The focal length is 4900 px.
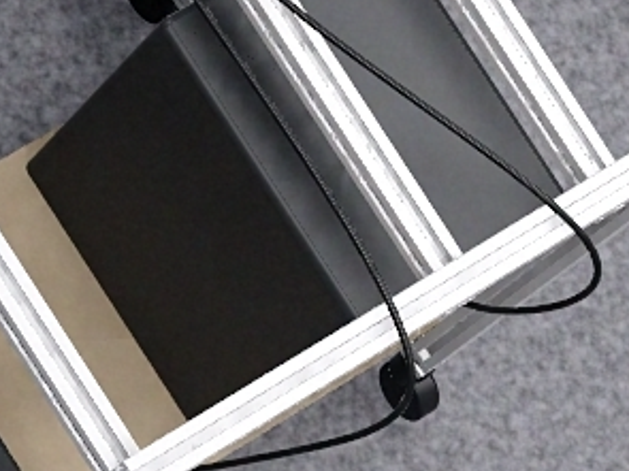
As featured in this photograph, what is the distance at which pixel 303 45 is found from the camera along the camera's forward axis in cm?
250.1

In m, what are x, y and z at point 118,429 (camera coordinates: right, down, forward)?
(-0.096, 0.095, 2.394)

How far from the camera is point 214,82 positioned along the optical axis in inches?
107.58

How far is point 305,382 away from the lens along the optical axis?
2.415 m

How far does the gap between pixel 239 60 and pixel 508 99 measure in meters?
0.809

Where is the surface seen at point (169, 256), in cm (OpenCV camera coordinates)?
(-8.5, 1.2, 286.2)

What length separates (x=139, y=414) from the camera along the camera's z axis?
294.3 centimetres

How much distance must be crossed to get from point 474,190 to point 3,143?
0.410 metres

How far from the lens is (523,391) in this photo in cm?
313.9

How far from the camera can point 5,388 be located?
9.571 ft

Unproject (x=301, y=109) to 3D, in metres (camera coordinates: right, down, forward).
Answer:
(-0.007, -0.070, 2.747)

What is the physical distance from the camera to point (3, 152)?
3061 millimetres

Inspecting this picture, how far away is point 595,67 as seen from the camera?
3.230 m

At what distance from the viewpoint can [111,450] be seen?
239.6cm
